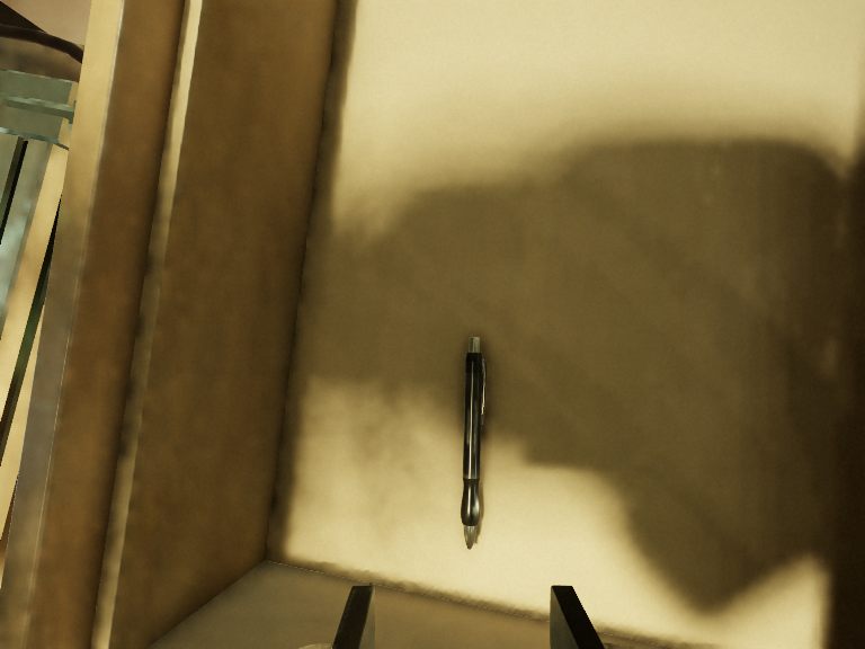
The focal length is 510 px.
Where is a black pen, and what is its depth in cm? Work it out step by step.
Pixel: (472, 514)
Endpoints: (470, 549), (477, 337)
Apparent size = √((477 - 470)² + (549 - 337)²) = 212 px
Physical size ≈ 14.3 cm
Distance from the camera = focal length · physical size / apparent size = 510 · 14.3 / 212 = 34.4 cm
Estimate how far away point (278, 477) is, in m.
0.39
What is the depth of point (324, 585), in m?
0.36
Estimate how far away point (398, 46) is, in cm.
39.3
